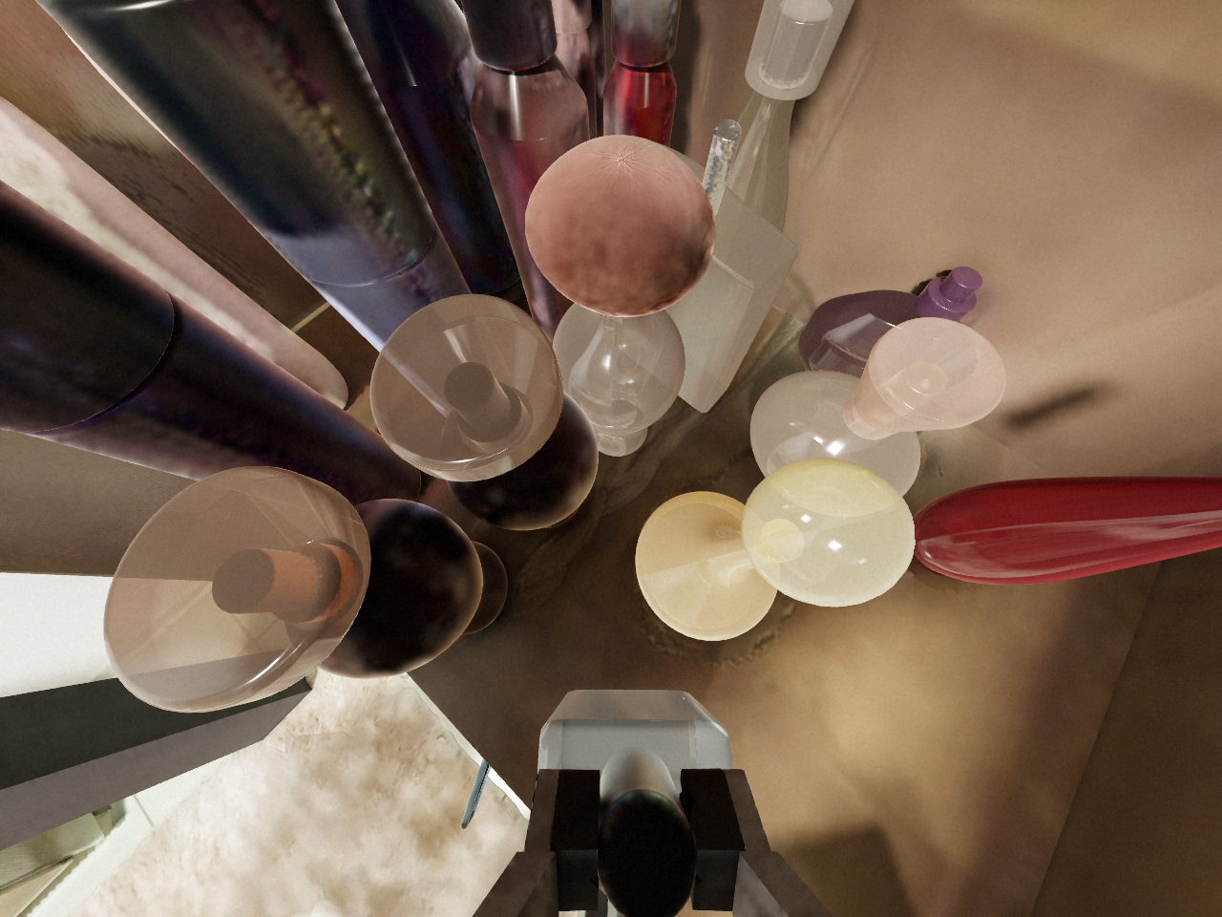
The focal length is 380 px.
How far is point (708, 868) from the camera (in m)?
0.076
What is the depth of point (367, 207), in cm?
10.5
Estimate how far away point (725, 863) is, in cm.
7.6
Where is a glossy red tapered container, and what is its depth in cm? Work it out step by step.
Pixel: (994, 540)
Edges: (1066, 476), (1070, 578)
Apparent size = √((1070 - 1066)² + (578 - 476)²) = 102 px
Actual size ≈ 4.1 cm
Distance from the camera = focal length · actual size / apparent size = 380 · 4.1 / 102 = 15.3 cm
